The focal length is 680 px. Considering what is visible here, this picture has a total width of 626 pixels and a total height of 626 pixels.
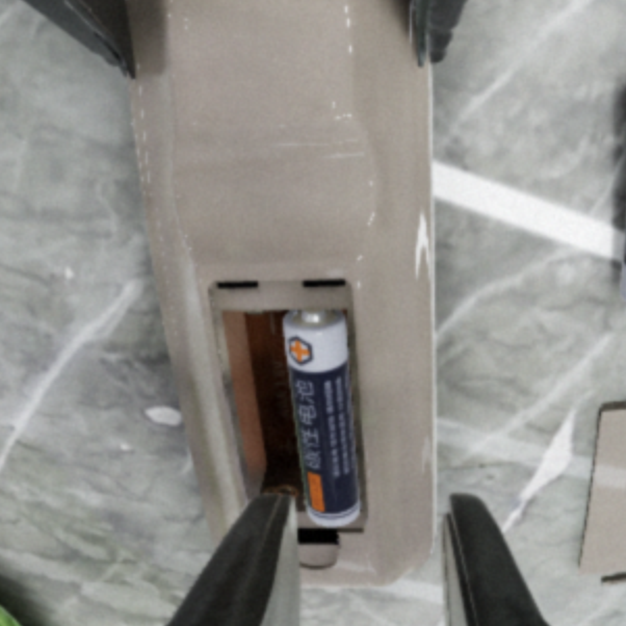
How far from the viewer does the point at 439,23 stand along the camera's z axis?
0.091m

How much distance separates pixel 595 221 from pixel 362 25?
0.200ft

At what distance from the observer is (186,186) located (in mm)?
107

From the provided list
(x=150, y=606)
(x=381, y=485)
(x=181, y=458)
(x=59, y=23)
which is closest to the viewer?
(x=59, y=23)

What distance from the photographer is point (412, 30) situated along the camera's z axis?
0.097 meters

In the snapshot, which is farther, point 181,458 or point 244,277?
point 181,458

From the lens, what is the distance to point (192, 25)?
0.093m

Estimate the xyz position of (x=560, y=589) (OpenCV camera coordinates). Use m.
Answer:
(0.064, 0.077, 0.167)

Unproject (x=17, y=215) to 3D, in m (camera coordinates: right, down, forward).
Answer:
(-0.063, -0.019, 0.136)

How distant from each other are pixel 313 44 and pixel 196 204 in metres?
0.032

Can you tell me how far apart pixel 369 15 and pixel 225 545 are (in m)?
0.074

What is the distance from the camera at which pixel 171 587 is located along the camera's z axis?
18.1 centimetres

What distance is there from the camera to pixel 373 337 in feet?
0.373

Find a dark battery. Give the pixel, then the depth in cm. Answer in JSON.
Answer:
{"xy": [329, 458], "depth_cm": 11.8}

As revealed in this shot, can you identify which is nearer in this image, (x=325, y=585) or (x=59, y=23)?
(x=59, y=23)

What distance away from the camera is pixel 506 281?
0.424 feet

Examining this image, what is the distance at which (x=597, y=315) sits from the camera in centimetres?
13.0

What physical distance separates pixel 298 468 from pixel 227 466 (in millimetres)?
21
